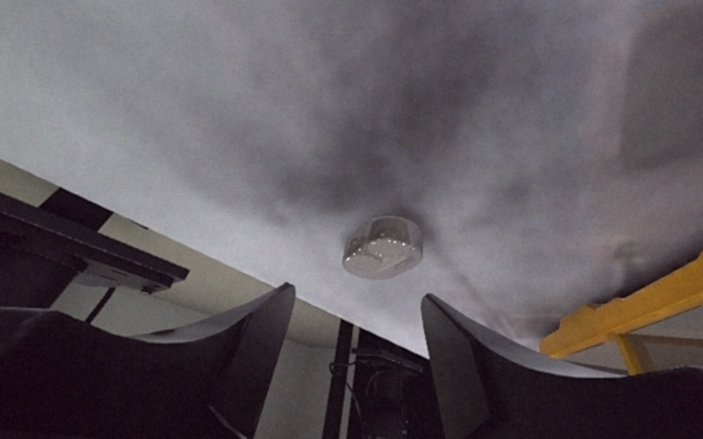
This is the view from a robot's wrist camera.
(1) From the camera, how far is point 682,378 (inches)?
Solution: 1.2 inches
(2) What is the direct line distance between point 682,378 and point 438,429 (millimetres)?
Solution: 1372 millimetres
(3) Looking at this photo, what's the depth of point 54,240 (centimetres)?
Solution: 20.4 centimetres
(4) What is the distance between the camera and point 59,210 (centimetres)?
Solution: 22.0 centimetres
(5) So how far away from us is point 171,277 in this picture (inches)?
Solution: 10.3 inches
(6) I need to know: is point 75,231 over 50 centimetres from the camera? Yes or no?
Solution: No
